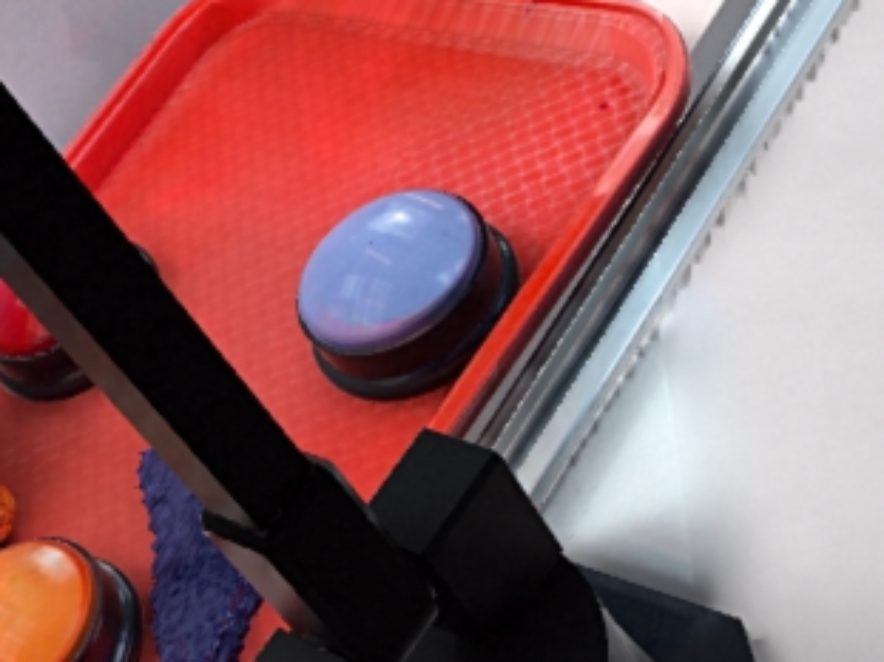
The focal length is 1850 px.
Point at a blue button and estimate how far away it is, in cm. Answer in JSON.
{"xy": [444, 299], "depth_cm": 63.1}
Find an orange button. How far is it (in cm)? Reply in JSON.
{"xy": [9, 637], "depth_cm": 63.1}
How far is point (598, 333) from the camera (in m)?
0.640
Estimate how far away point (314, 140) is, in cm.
76.6
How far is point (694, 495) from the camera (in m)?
0.582
